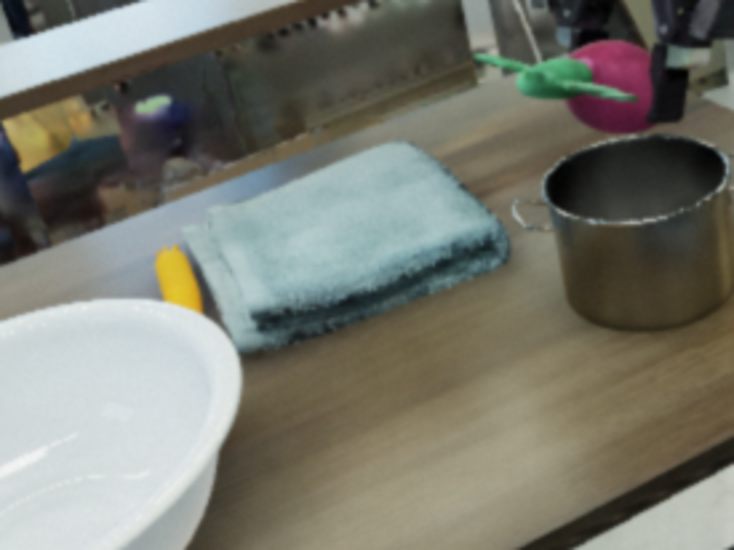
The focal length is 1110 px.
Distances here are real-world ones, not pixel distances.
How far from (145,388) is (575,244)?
0.733ft

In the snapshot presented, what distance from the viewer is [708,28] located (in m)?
0.468

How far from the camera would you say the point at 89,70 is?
714 mm

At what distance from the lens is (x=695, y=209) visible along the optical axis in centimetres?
51.9

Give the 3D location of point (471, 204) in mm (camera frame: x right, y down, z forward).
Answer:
(63, -43, 666)

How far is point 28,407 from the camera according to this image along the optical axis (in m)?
0.574

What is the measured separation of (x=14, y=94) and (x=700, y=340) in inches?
17.42

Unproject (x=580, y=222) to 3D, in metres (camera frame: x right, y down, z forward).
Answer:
(0.104, -0.026, 0.534)

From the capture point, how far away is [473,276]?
636 millimetres

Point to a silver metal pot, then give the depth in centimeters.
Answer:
[671, 228], 52.3 centimeters

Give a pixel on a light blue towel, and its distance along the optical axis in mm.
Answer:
(428, 220), 660 mm

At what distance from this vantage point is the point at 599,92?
1.523ft

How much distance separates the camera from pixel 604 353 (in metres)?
0.550

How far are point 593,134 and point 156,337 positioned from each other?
0.356 m

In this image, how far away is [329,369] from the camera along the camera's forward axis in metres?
0.595
